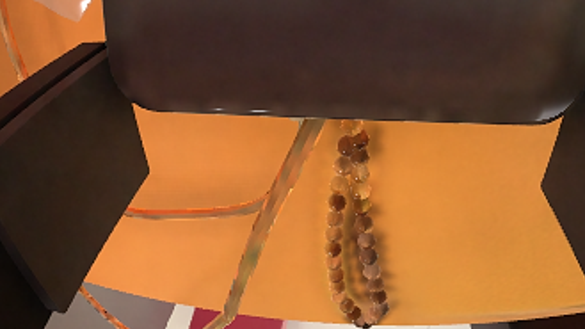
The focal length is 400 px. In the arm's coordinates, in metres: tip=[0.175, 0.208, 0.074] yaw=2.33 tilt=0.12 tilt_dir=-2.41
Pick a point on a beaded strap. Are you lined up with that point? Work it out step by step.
Beaded strap: at (351, 146)
Where the gripper would land: (349, 53)
Error right in the image ~ 0.001 m
Error up in the image ~ -0.026 m
Image right, in the arm's axes = (cos(yaw), sin(yaw)) = (cos(2.33), sin(2.33)) = (-0.688, 0.725)
Image up, in the arm's axes = (-sin(yaw), cos(yaw)) = (-0.725, -0.688)
Move = error right * image right + error up * image up = 0.001 * (-0.688, 0.725) + (-0.026) * (-0.725, -0.688) = (0.018, 0.019) m
Goal = tip + move = (0.175, 0.208) + (0.018, 0.019) = (0.193, 0.227) m
Distance to move = sqrt(0.018**2 + 0.019**2) = 0.026 m
Lined up (within 0.02 m)? 0.026 >= 0.02, so no
